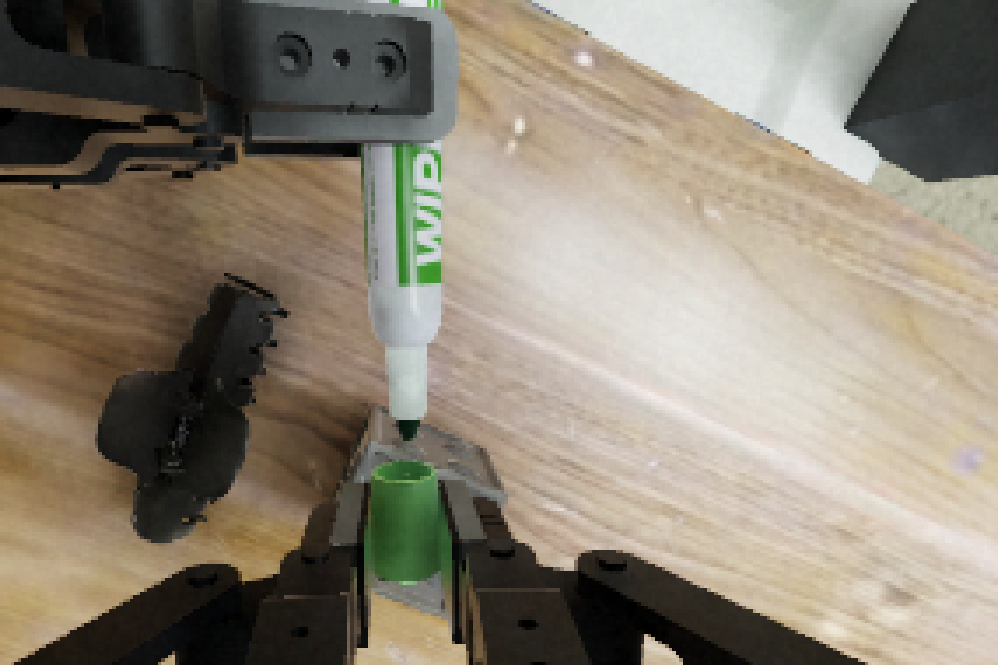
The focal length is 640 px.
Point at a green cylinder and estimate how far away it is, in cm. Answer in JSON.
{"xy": [404, 526], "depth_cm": 14.2}
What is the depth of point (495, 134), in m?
0.242
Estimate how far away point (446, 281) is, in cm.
25.5
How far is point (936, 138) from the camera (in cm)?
65.4
